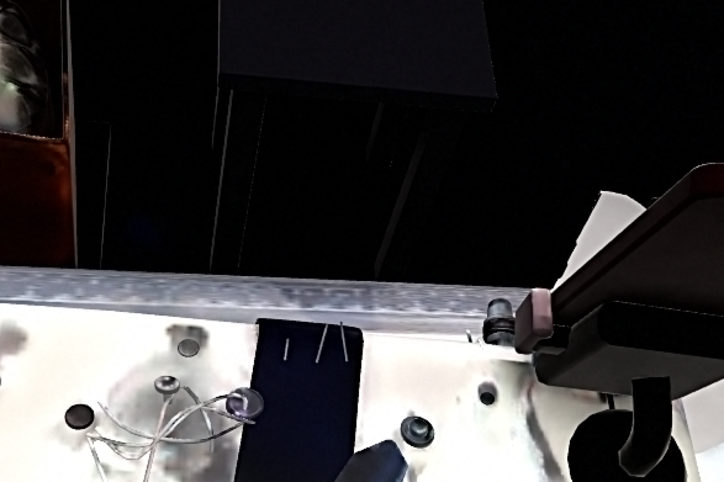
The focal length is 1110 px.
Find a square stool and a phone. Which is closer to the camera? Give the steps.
Square stool: pixel (280, 1), depth ~ 120.8 cm
Phone: pixel (702, 228), depth ~ 29.5 cm
Comparison: 29.5 < 120.8
Answer: phone
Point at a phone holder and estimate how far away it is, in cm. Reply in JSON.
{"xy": [692, 353], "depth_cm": 35.8}
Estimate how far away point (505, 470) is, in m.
0.402
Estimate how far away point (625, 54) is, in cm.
196.5
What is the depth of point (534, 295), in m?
0.380
